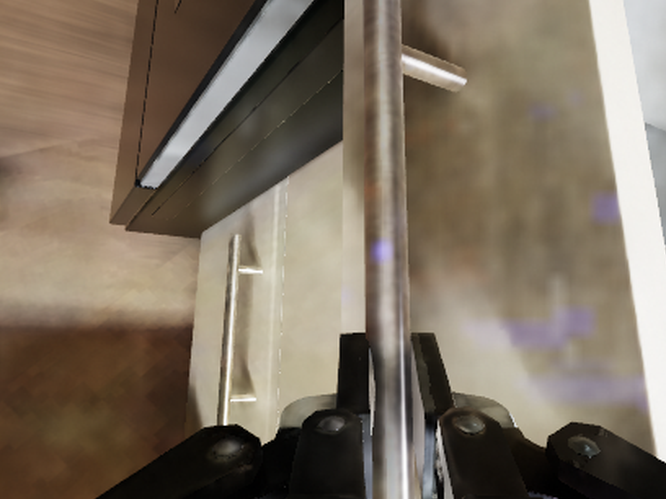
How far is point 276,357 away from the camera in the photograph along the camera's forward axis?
0.510m

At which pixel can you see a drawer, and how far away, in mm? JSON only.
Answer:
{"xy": [252, 348], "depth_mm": 567}

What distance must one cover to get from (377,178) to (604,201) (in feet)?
0.188

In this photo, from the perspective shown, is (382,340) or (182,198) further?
(182,198)

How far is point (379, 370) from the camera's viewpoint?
0.129 m

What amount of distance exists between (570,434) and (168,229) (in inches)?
31.42

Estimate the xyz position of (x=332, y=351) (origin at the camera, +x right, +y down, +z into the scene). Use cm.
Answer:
(0.0, 8.0, 41.6)

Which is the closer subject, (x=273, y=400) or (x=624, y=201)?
(x=624, y=201)

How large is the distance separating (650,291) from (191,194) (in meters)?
0.578

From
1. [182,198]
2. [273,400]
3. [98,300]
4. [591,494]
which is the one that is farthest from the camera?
[98,300]

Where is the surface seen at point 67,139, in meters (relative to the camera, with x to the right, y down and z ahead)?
(-0.424, -0.179, 0.827)

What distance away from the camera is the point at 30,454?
0.749m

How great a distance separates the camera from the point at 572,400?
122 mm

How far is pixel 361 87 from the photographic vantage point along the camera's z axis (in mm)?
225

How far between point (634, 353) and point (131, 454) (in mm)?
836

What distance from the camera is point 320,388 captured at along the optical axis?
0.425 meters

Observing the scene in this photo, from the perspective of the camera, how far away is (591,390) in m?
0.118

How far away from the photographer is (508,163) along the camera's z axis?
0.146 metres
